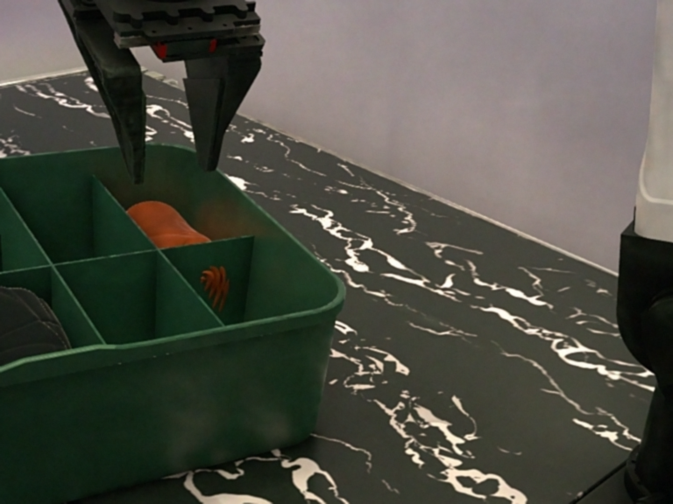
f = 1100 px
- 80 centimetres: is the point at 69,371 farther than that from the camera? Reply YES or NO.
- NO.
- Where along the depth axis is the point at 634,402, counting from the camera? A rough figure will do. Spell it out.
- Sixty-four centimetres.
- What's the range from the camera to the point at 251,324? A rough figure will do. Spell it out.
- Fifty-one centimetres.
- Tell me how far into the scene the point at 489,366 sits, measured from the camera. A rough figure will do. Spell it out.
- Sixty-seven centimetres.
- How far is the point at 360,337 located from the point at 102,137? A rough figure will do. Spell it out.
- Thirty-eight centimetres.
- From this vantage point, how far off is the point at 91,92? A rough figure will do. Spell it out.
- One hundred six centimetres.
